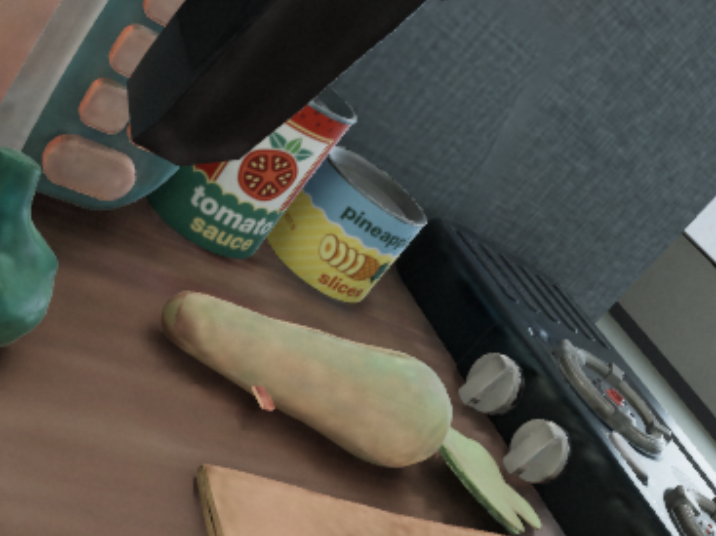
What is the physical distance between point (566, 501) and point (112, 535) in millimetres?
238

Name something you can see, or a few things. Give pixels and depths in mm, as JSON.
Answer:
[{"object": "toy vegetable", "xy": [377, 427], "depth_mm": 274}]

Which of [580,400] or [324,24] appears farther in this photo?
[580,400]

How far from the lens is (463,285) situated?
0.45m

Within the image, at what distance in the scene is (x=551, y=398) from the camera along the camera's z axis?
0.38 metres

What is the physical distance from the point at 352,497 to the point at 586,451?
0.14 meters

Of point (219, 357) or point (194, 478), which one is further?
point (219, 357)

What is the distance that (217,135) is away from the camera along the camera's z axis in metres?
0.10

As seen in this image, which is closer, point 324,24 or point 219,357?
point 324,24

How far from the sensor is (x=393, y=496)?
28.5 cm

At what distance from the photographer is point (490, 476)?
0.32 m

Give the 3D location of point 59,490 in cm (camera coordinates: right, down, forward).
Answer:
(-7.9, 5.5, 18.7)

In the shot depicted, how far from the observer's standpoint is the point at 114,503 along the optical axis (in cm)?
19.5

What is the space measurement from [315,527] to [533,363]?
0.651 feet

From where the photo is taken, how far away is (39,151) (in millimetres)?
270

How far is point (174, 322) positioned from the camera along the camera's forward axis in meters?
0.26

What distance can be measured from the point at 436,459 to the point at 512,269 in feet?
0.71

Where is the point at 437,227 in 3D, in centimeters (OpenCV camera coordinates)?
(5.0, -2.6, 49.0)
